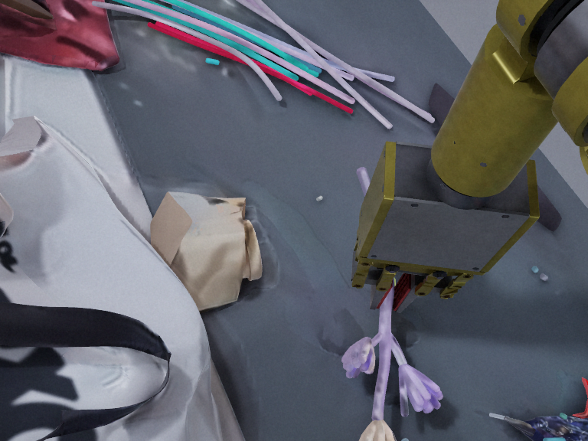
depth of the spot at (520, 429)
Report lengths in cm. No need to be exact. Write numbers in words.

Fifty-five centimetres.

depth of the spot at (25, 106)
Report lengths in cm. No need to be exact. Write numbers in words.

Sixty-eight centimetres.

depth of the spot at (59, 56)
Report lengths in cm. No need to be exact. Write numbers in words.

Sixty-nine centimetres.

depth of the spot at (69, 249)
Report lengths in cm. No need to be exact. Write numbers in words.

Forty-nine centimetres.

